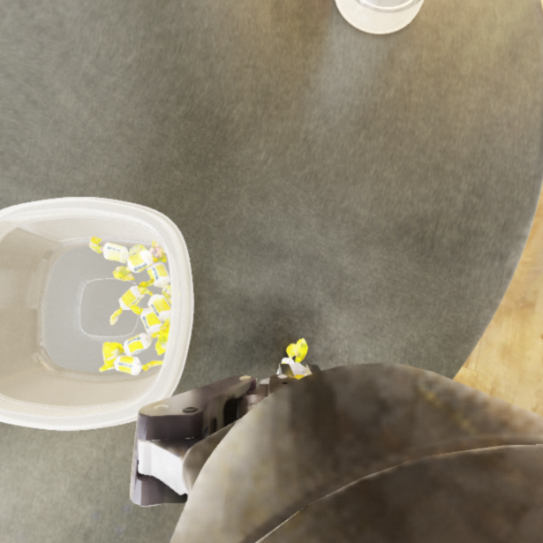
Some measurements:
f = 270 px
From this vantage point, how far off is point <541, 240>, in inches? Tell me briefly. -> About 42.2 in from the camera.
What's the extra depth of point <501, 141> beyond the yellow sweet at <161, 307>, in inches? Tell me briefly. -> About 1.9 in further away.
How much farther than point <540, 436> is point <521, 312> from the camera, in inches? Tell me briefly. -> Estimated 40.0 in.
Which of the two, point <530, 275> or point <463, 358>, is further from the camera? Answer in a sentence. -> Point <530, 275> is the more distant one.
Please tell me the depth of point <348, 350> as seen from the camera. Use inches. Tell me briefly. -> 10.4 in or so.
